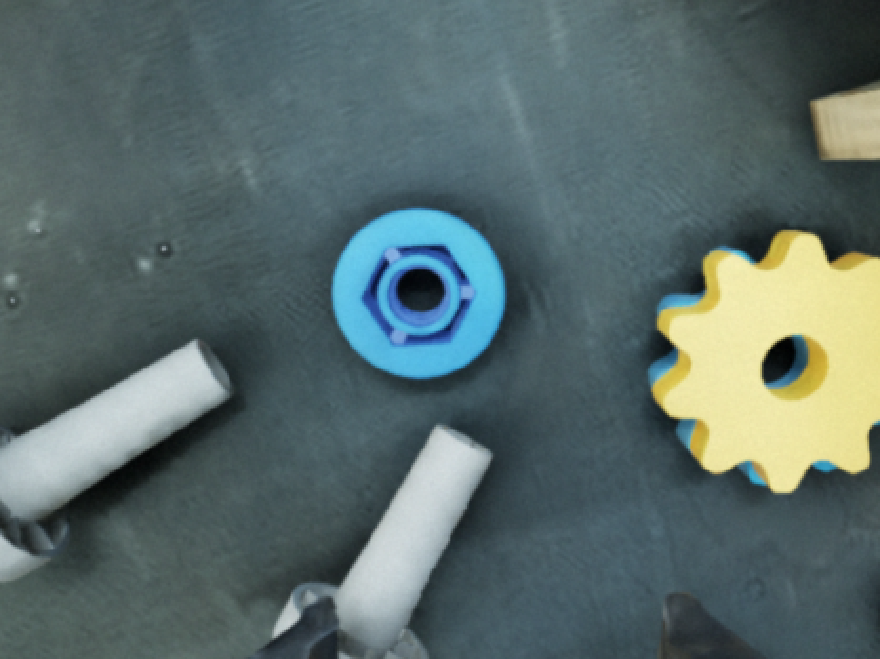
Question: How wide is the blue round nut at pixel 461,311 from the gripper's point of view? Reply in plain English.
Answer: Best guess: 3.4 cm.

Question: How far away does the light grey cylinder at pixel 10,490 sit from the point where this was shot? Reply in plain English.
Answer: The light grey cylinder at pixel 10,490 sits about 14.4 cm away.

Question: Please give distance of the blue round nut at pixel 461,311 from the yellow gear at pixel 772,421. Reply in plain English.
Answer: Roughly 6.7 cm in a straight line.

Question: Give the depth of the blue round nut at pixel 461,311 relative to the camera. Reply in plain English.
Answer: The camera is 15.9 cm from the blue round nut at pixel 461,311.

Question: i need the depth for the yellow gear at pixel 772,421
Reply in plain English.
Answer: Depth: 15.3 cm.

